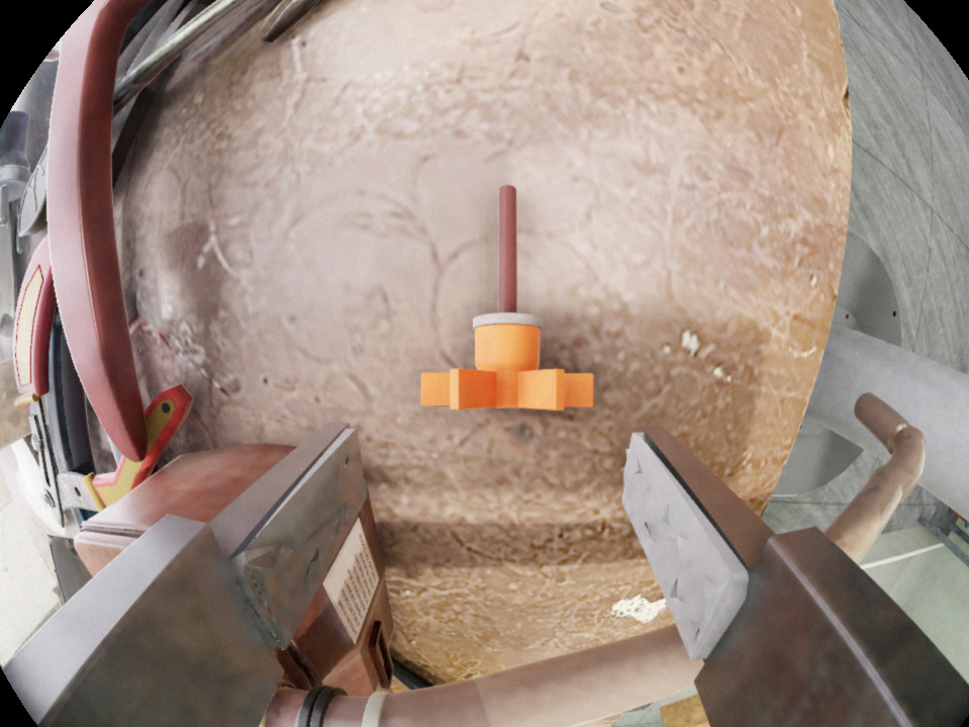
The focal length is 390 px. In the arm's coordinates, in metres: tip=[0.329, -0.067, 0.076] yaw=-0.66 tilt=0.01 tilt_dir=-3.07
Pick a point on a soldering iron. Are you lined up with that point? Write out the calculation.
Soldering iron: at (300, 4)
Where the gripper would land: (497, 416)
Gap right in the picture ≈ -0.050 m
Gap up in the picture ≈ 0.112 m
Picture right, in the arm's axes = (cos(yaw), sin(yaw)) = (cos(-0.66), sin(-0.66)) = (0.790, -0.613)
Picture up, in the arm's axes = (-sin(yaw), cos(yaw)) = (0.613, 0.790)
Move = gap right × picture right + gap up × picture up = -0.050 × (0.790, -0.613) + 0.112 × (0.613, 0.790) = (0.029, 0.119) m
Target = tip + move = (0.329, -0.067) + (0.029, 0.119) = (0.358, 0.052) m
Length of the move = √(0.029² + 0.119²) = 0.122 m
Lined up (within 0.02 m)? 0.122 ≥ 0.02, so no
